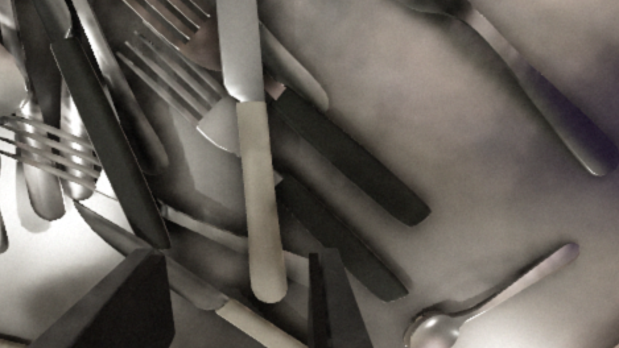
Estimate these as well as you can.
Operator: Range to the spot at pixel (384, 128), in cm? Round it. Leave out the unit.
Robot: 16
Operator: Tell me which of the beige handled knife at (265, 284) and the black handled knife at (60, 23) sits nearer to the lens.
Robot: black handled knife
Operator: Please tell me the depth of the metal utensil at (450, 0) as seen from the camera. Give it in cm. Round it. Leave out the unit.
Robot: 14
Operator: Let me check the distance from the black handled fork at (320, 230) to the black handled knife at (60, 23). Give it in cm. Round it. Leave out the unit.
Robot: 14
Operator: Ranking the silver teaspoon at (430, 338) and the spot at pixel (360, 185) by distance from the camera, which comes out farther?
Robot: silver teaspoon at (430, 338)
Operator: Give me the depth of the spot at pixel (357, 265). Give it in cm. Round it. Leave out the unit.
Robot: 17
